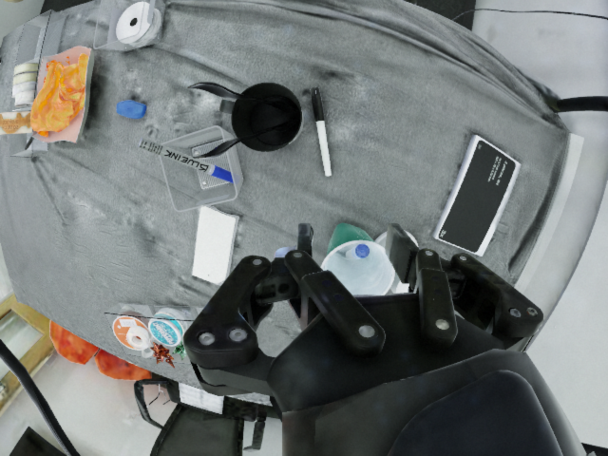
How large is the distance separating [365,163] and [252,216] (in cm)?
20.1

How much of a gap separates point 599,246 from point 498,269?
0.234m

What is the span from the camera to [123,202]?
17.04 inches

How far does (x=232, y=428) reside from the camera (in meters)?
1.019

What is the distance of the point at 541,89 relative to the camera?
0.325 m

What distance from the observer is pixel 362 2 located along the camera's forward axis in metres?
0.298

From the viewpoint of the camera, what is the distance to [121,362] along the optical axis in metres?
1.297

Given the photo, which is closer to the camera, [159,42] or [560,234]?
[159,42]

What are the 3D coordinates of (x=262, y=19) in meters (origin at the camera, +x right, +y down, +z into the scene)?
(-0.064, -0.322, 0.322)

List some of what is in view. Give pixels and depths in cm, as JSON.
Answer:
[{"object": "clear square box", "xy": [113, 14], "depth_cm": 26.8}, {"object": "flat rectangular box", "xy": [464, 228], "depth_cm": 41.3}, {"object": "white flat rectangle", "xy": [218, 260], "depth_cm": 45.4}, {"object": "blue ink marker", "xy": [160, 147], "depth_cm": 30.9}]

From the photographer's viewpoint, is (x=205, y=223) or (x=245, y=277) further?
(x=205, y=223)

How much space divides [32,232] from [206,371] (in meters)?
0.824

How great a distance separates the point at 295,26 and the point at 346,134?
0.193m

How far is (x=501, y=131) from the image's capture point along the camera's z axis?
36.6 cm

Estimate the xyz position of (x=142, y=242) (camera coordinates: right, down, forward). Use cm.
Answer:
(-31.9, 2.9, 46.1)

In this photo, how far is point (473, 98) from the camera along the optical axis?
0.352 m

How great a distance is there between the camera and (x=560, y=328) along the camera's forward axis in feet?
1.034

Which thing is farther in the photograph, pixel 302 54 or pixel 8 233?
pixel 8 233
